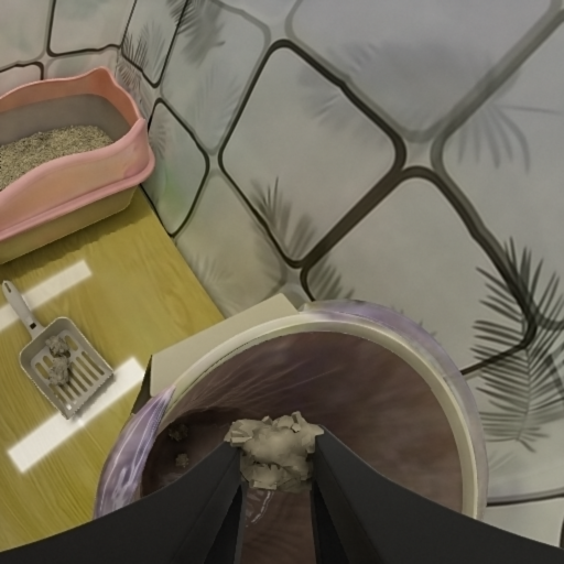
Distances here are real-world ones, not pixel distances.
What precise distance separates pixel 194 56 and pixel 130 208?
0.980 feet

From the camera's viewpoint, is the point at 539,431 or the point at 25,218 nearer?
the point at 539,431

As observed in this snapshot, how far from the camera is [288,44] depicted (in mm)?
227

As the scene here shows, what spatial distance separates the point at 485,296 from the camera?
211mm

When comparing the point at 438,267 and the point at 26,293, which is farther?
the point at 26,293

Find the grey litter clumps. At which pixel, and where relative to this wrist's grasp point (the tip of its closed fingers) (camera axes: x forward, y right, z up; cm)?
(62,364), offset (22.7, -28.7, -6.3)

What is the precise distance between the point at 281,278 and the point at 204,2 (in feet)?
1.307

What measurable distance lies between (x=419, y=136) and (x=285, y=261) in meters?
0.207

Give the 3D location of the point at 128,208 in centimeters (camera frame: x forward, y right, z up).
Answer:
(48.7, -28.9, 13.8)

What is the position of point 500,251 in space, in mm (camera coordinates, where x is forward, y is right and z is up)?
(189, 176, 24)

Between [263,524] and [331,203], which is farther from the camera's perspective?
[263,524]

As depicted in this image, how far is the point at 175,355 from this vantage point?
115 millimetres

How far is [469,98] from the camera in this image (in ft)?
0.505

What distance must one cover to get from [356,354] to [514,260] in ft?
0.499

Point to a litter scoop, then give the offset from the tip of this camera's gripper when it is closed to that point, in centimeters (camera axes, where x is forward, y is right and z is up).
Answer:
[28,355], offset (21.2, -34.3, -5.5)

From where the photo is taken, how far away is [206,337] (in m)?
0.126

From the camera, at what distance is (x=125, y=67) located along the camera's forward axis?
1.365 feet

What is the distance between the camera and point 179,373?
4.39 inches

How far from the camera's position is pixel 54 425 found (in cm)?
27.1

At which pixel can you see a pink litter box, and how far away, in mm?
(63, 195), 312 mm
